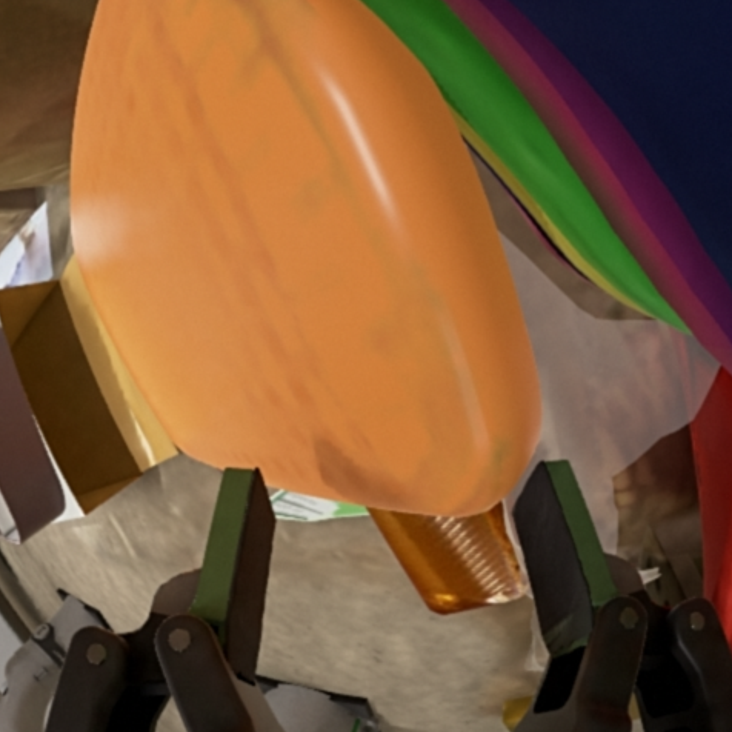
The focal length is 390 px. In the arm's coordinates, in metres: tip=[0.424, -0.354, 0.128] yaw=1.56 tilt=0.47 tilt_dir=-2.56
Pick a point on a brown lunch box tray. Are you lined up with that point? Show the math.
Brown lunch box tray: pixel (19, 457)
Spot straight below the gripper: (430, 385)
Offset right in the image ≈ -0.311 m
Offset up in the image ≈ -0.080 m
Image right, in the arm's axes = (cos(yaw), sin(yaw)) = (cos(1.56), sin(1.56)) = (0.011, 1.000)
Image up, in the arm's axes = (-sin(yaw), cos(yaw)) = (-1.000, 0.011)
Move = offset right * image right + offset up * image up = -0.311 * (0.011, 1.000) + (-0.080) * (-1.000, 0.011) = (0.077, -0.312) m
Target = tip + move = (0.424, -0.354) + (0.077, -0.312) = (0.501, -0.666) m
Length of the move = sqrt(0.077^2 + (-0.312)^2) = 0.321 m
Lined up (within 0.02 m)? 0.321 >= 0.02, so no
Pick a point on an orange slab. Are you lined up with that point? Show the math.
Orange slab: pixel (262, 317)
Spot straight below the gripper: (430, 385)
Offset right in the image ≈ -0.032 m
Offset up in the image ≈ 0.041 m
Image right, in the arm's axes = (cos(yaw), sin(yaw)) = (cos(1.56), sin(1.56)) = (0.011, 1.000)
Image up, in the arm's axes = (-sin(yaw), cos(yaw)) = (-1.000, 0.011)
Move = offset right * image right + offset up * image up = -0.032 * (0.011, 1.000) + 0.041 * (-1.000, 0.011) = (-0.041, -0.032) m
Target = tip + move = (0.424, -0.354) + (-0.041, -0.032) = (0.383, -0.386) m
Length of the move = sqrt((-0.041)^2 + (-0.032)^2) = 0.052 m
Lined up (within 0.02 m)? 0.052 >= 0.02, so no
